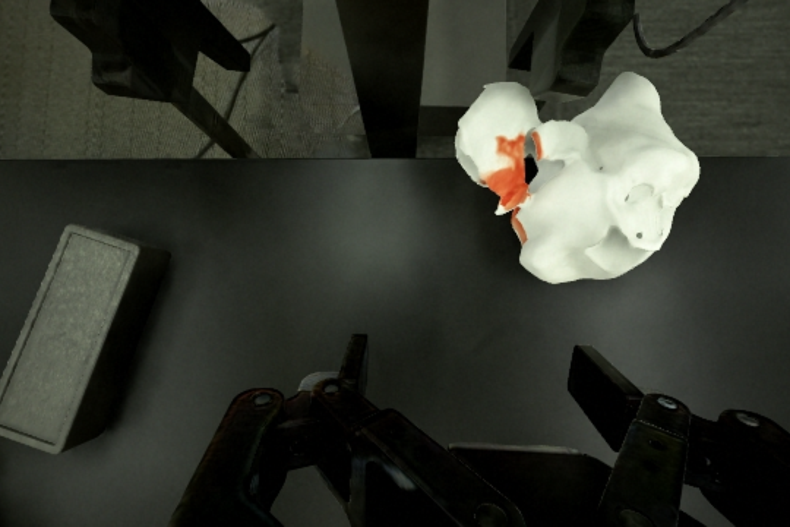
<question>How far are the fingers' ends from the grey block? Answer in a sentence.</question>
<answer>The distance separating the grey block from the fingertips is 22.8 centimetres.</answer>
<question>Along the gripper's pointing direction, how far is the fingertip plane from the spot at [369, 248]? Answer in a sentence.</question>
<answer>Measured along the approach axis, the fingertips are short of the spot at [369, 248] by 9.0 centimetres.</answer>
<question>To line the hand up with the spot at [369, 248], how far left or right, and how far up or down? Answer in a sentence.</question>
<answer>Relative to where the gripper currently aims, the spot at [369, 248] lies 5.1 centimetres left and 2.8 centimetres up.</answer>
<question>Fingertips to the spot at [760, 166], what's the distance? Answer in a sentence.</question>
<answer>The distance from the fingertips to the spot at [760, 166] is 25.3 centimetres.</answer>
